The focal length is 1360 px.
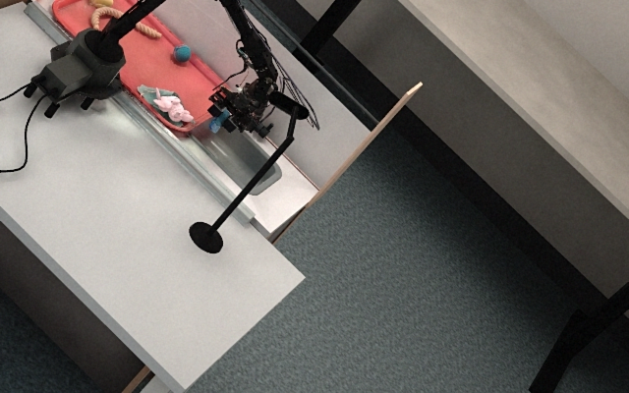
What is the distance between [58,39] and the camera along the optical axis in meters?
2.942

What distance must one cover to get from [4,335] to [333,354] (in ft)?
3.652

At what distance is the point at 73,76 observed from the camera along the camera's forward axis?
2.737m

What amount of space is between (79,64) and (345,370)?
159.4cm

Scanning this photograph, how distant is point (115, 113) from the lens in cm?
290.6

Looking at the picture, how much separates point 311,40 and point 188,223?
2.108 meters

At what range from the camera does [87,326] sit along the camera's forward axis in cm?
321.9

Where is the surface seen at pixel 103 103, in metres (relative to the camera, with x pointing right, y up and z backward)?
(-0.449, 0.198, -2.904)

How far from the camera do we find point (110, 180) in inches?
107.83

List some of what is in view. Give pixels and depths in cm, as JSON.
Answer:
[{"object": "pink bunny", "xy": [180, 113], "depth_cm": 294.0}, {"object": "cream twisted rope", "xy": [95, 19], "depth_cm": 302.8}]

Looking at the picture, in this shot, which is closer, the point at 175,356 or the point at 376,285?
the point at 175,356

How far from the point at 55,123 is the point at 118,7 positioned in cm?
49.9

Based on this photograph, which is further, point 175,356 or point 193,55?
point 193,55

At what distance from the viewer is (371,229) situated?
4670 mm

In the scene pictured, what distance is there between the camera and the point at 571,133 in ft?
14.135

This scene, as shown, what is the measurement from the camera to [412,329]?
4406 mm

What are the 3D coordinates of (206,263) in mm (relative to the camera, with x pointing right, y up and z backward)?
(-217, -135, -2745)

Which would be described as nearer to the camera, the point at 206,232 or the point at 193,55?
the point at 206,232
